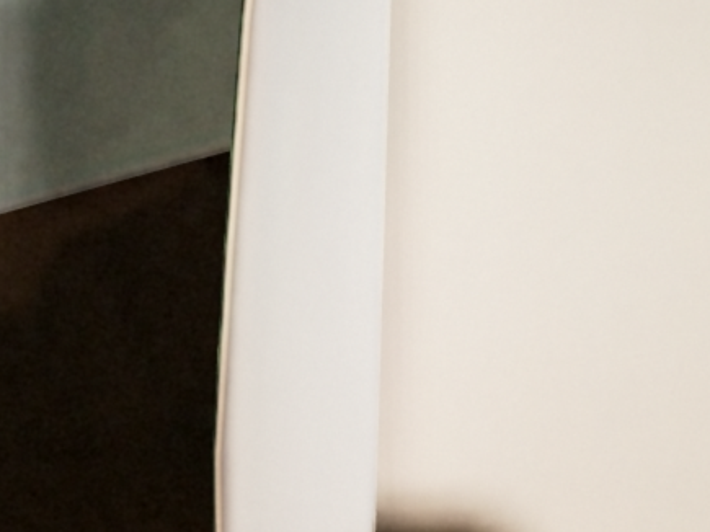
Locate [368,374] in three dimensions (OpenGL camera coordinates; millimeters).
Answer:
(1, -9, -131)

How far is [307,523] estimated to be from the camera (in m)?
0.10

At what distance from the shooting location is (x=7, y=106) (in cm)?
35.4

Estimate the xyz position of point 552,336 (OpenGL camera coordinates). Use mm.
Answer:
(18, -7, -145)

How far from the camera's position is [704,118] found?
0.442 ft

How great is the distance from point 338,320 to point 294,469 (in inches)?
0.69

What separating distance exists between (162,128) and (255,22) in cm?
30.2

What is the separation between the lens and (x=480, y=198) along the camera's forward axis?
13.9cm

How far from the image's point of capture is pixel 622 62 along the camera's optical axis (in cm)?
13.3

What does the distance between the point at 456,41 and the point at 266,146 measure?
0.06 m

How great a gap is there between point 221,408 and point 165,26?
29.4 centimetres

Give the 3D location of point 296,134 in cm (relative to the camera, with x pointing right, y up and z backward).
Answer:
(-0.3, 0.7, -8.0)

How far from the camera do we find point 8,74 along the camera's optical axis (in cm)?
35.1

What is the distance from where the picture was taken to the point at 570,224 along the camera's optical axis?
0.14 metres

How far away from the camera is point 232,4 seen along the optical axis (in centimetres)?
35.6

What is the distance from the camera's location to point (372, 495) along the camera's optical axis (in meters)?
0.15
